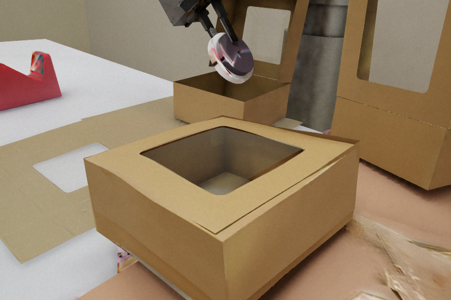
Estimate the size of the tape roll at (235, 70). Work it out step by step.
Physical size ≈ 9.1 cm
Edges: (212, 38), (250, 76)
Size in the image = √((250 − 212)² + (76 − 38)²) = 54 px
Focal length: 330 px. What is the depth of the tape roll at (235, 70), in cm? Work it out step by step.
Distance from the camera = focal length × physical size ÷ size in the image = 330 × 9.1 ÷ 54 = 55.6 cm
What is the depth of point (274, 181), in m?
0.22
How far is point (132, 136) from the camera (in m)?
0.54
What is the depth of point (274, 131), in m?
0.31
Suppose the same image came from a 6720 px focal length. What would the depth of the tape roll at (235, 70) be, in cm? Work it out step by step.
Distance from the camera = focal length × physical size ÷ size in the image = 6720 × 9.1 ÷ 54 = 1132.4 cm
